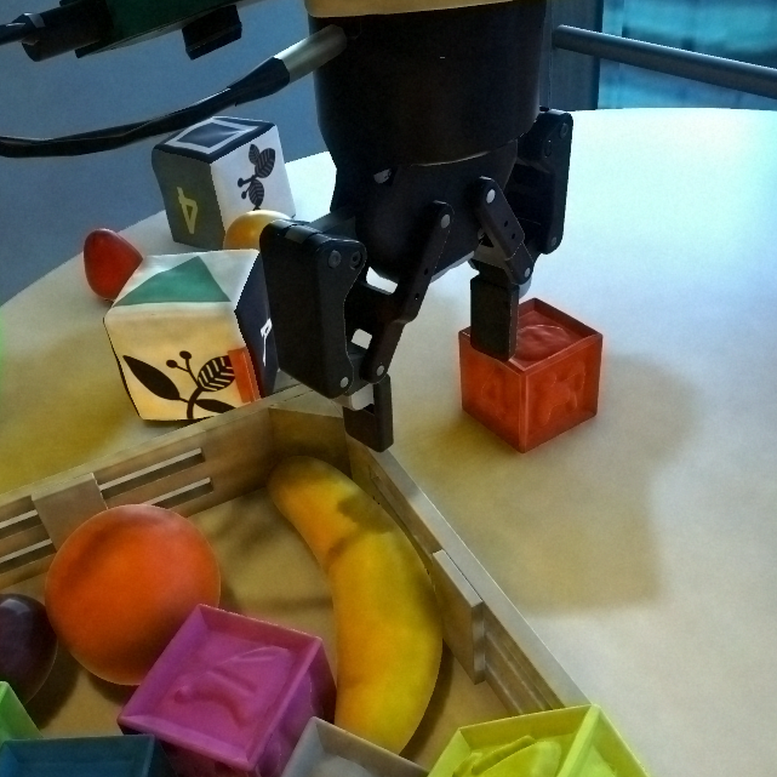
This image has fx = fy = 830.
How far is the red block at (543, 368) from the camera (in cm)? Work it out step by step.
Physical size ≈ 8.5 cm
Endpoints: (462, 405), (602, 342)
Size in pixels = √((602 − 462)² + (405 − 342)²) = 154 px
Distance = focal length × physical size / size in pixels = 830 × 8.5 / 154 = 45.8 cm
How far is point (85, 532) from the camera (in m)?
0.335
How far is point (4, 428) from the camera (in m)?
0.533
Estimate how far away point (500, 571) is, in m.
0.384
